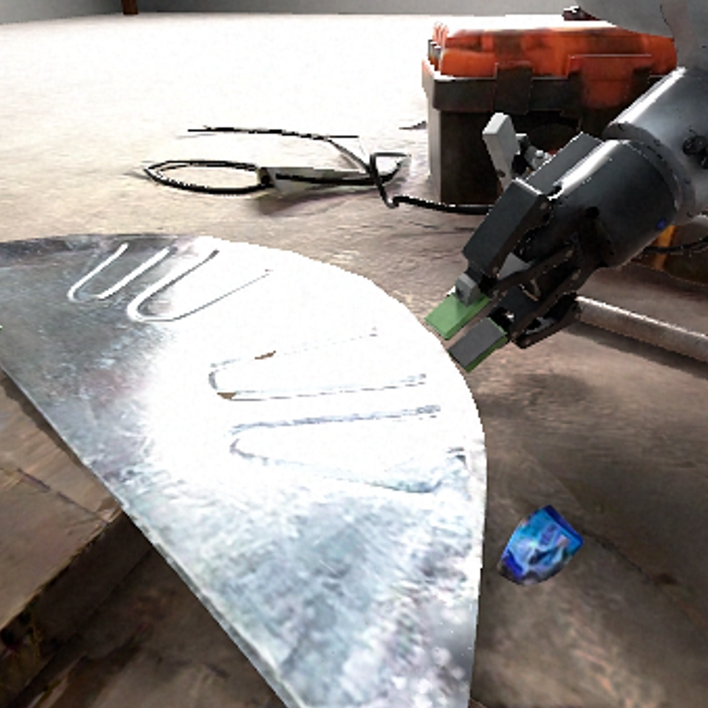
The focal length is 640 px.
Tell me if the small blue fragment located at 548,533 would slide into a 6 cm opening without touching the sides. Yes.
